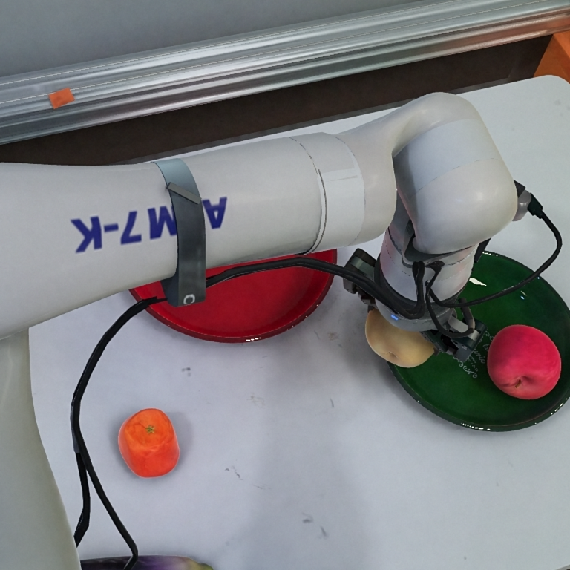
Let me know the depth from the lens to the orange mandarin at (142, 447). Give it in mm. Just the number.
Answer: 982
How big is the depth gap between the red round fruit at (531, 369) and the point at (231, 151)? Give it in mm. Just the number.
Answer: 477
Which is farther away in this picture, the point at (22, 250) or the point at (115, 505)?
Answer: point at (115, 505)
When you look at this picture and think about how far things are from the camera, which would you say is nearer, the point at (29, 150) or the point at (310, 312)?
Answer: point at (310, 312)
